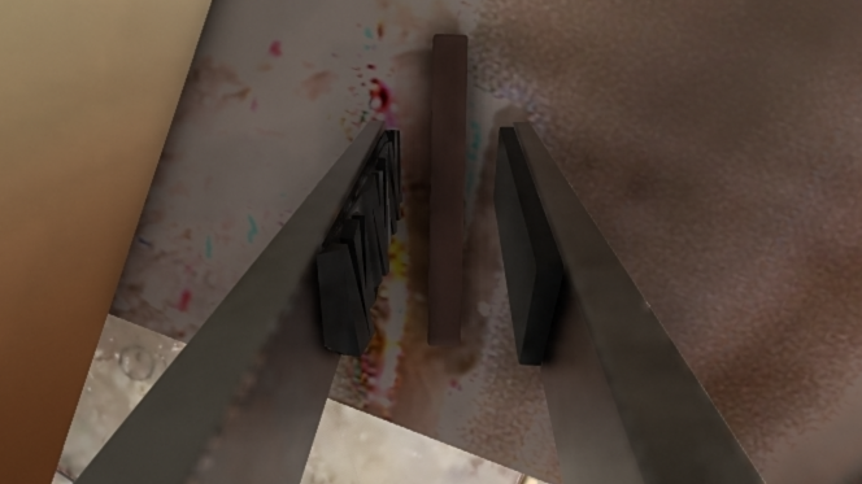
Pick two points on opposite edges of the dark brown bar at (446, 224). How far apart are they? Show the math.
True size ≈ 8.2 cm
Edge pixels: (445, 346), (450, 33)
Size in the image = √((450 − 445)² + (346 − 33)²) = 313 px
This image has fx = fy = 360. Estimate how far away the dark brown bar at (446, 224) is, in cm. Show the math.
Distance from the camera = focal length × true size / size in the image = 360 × 8.2 / 313 = 9.4 cm
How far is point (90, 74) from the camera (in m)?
0.078
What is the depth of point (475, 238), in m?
0.105
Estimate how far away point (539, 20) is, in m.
0.099
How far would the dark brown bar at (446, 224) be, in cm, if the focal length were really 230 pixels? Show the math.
Distance from the camera = focal length × true size / size in the image = 230 × 8.2 / 313 = 6.0 cm
